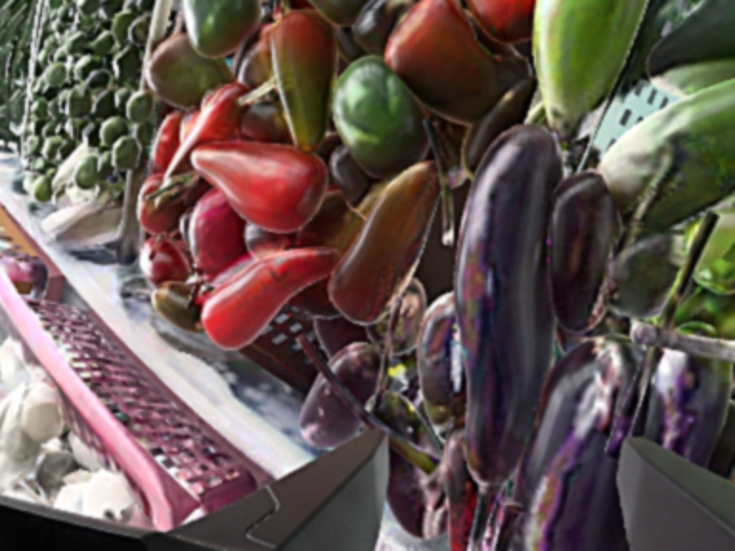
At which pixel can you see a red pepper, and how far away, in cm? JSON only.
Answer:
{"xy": [244, 169], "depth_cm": 27.8}

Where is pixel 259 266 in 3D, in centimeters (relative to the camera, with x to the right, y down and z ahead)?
(-5.6, -0.5, 28.6)

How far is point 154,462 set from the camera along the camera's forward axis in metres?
0.24

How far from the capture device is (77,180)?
1.318 ft

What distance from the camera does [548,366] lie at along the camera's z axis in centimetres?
18.5

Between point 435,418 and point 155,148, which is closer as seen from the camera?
point 435,418

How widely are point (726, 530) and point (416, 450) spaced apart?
153 mm

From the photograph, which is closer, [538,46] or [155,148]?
[538,46]

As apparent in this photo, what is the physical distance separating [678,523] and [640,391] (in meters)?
0.08

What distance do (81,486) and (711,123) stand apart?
315 mm

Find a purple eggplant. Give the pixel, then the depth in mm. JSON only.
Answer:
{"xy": [515, 253], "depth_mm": 178}

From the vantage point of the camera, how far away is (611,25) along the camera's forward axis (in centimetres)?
16.0

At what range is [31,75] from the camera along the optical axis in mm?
529

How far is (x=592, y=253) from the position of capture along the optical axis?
0.563 ft

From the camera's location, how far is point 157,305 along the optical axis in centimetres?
35.1

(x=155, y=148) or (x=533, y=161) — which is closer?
(x=533, y=161)

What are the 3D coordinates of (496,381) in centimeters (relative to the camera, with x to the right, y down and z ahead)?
(4.3, 3.6, 18.1)

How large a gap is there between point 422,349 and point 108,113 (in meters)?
0.34

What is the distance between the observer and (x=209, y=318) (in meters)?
0.32
